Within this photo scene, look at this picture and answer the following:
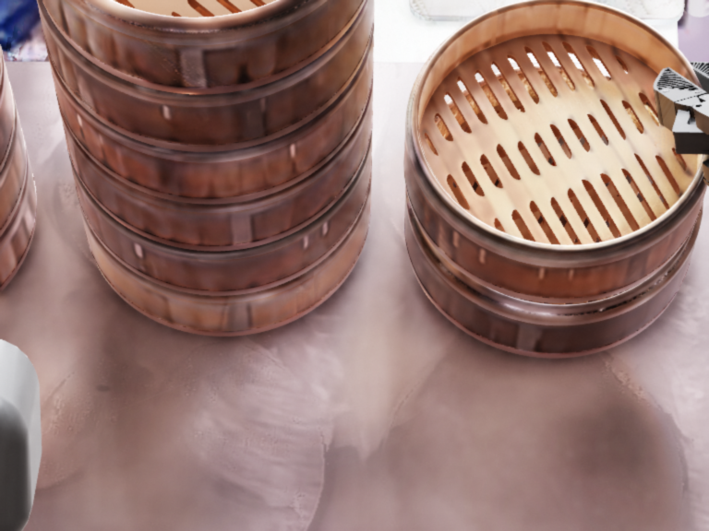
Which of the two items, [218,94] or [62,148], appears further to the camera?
[62,148]

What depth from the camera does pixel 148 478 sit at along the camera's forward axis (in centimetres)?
152.6

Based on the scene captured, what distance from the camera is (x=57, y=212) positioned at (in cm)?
163.0

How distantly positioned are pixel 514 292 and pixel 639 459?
0.152 metres

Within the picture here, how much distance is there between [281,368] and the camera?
1.568m

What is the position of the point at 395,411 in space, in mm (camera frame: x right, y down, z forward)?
(29, 103, 1551)

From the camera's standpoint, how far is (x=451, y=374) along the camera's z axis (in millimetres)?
1565

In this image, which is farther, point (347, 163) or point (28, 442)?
point (347, 163)

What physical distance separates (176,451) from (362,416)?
0.132 metres

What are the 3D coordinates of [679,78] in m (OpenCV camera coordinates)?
(0.222, -0.127, 1.499)

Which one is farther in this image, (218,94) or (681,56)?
(681,56)

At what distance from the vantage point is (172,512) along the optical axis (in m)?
1.514

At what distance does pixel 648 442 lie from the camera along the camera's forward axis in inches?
60.62

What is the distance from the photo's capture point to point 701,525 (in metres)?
1.510

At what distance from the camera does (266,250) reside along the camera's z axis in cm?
147.8

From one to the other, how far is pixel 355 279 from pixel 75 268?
0.673ft

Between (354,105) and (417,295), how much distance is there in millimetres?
224
